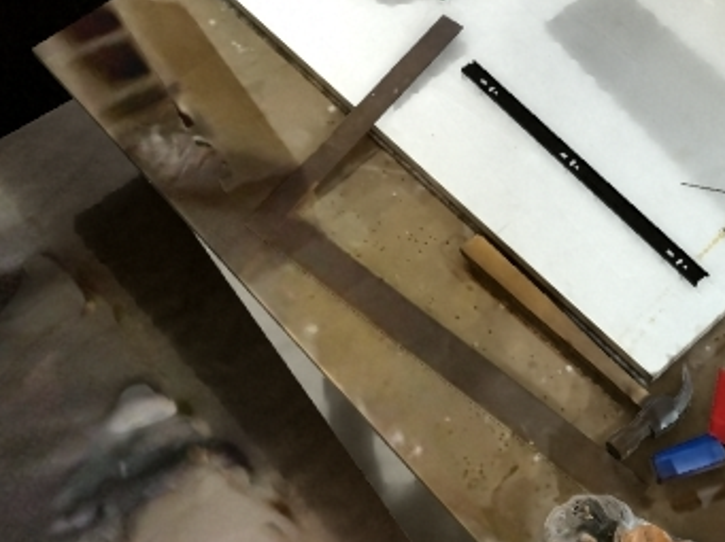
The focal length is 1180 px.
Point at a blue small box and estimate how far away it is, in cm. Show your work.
Position in the image: (666, 470)
Opposite edges: (652, 470), (722, 447)
Span in pixels = √((722 − 652)² + (470 − 447)²) = 74 px
Actual span ≈ 8.4 cm
Distance from the camera = focal length × actual span ÷ span in pixels = 1180 × 8.4 ÷ 74 = 133.9 cm
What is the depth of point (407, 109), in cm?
158.2
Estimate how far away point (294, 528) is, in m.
1.548
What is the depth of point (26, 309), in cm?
172.0
